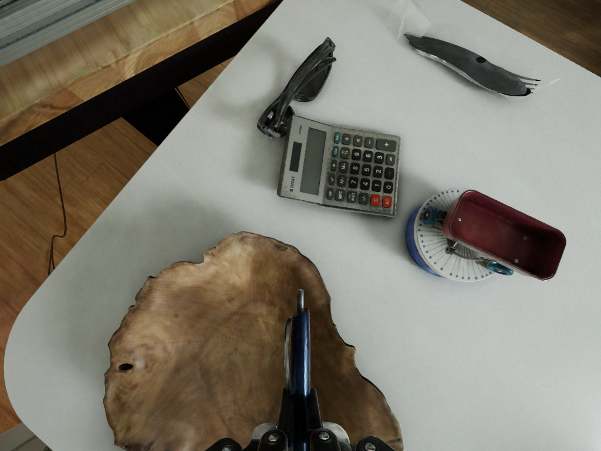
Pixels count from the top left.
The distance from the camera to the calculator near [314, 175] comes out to 27.8 cm.
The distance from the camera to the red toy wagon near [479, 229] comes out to 22.8 cm.
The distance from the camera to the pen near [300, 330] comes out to 13.4 cm.
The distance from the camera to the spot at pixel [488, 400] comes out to 25.8 cm.
